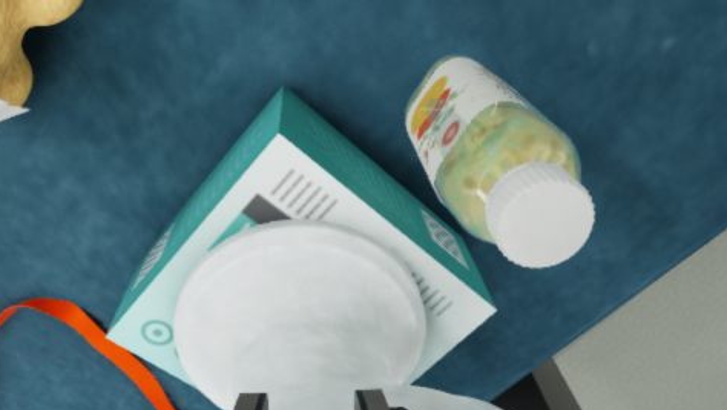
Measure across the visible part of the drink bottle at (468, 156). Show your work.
Real span ≈ 5.9 cm
Edges: (433, 187), (530, 103)
Apparent span = sqrt((530 - 433)^2 + (187 - 103)^2) = 128 px
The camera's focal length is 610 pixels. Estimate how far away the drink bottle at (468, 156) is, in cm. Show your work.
Distance from the camera = focal length * real span / apparent span = 610 * 5.9 / 128 = 28.1 cm
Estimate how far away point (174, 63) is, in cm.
36.6
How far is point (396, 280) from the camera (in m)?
0.327
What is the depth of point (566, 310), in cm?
48.8
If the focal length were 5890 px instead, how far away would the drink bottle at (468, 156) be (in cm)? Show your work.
Distance from the camera = focal length * real span / apparent span = 5890 * 5.9 / 128 = 271.5 cm
